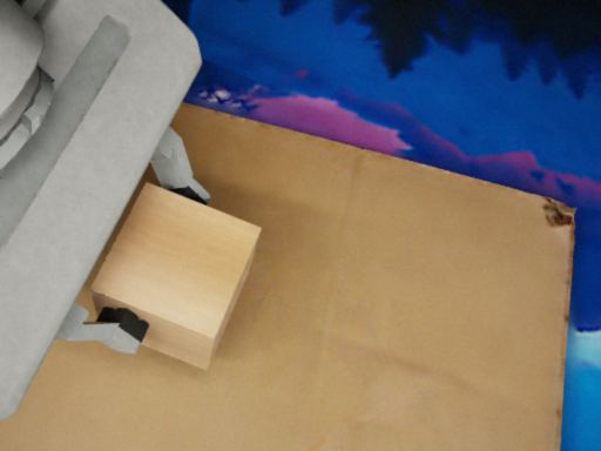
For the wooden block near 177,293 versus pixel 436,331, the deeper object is pixel 436,331.
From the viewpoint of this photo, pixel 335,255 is 43.9 cm away.
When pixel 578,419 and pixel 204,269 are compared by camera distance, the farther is pixel 578,419.
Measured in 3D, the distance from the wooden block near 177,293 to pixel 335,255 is 13.2 cm.
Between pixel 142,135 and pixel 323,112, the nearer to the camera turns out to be pixel 142,135.
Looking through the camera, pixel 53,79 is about 29.8 cm away.
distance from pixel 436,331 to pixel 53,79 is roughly 25.0 cm
